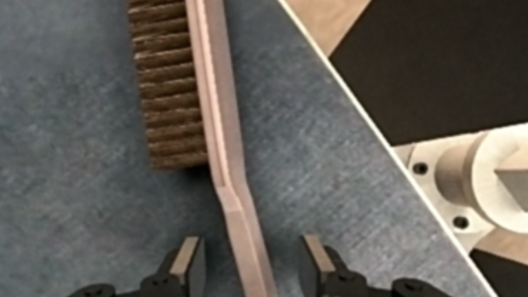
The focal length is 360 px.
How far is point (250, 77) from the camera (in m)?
0.17
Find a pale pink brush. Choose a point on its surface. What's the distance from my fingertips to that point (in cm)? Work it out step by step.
Where the fingertips would meet: pixel (251, 263), depth ≈ 15.3 cm
Pale pink brush: pixel (184, 66), depth ≈ 13.2 cm
Ahead = object depth − fingertip depth = 13.2 − 15.3 = -2.1 cm
Right of the fingertips ≈ -2.5 cm
Down from the fingertips ≈ -7.6 cm
Straight-line distance = √(ahead² + right² + down²) = √((-2.1)² + (-2.5)² + (-7.6)²) = 8.3 cm
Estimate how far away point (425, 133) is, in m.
0.37
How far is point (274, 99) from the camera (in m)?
0.17
